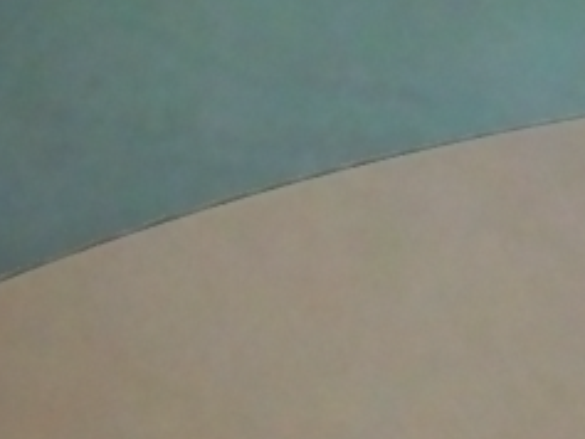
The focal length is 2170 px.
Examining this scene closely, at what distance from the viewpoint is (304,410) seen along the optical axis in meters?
0.443

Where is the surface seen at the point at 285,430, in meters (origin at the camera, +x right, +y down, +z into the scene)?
(-0.001, 0.043, 0.439)

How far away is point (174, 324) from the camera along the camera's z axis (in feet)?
1.533

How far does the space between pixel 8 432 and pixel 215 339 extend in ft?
0.158

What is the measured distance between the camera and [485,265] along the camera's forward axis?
0.476m

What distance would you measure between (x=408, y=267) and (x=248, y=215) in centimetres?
4.2

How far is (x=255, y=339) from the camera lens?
462 millimetres

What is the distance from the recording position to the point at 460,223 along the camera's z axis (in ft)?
1.602

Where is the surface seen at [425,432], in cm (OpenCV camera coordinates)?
(2.7, 4.3, 43.6)

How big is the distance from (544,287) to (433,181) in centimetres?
4.6

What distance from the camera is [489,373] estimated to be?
0.448 m

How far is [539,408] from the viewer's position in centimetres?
43.9

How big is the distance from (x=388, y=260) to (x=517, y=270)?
29 mm

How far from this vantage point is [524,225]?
486 mm

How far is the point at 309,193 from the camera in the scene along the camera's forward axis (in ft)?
1.642

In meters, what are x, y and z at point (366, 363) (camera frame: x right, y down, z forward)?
(0.015, 0.030, 0.453)
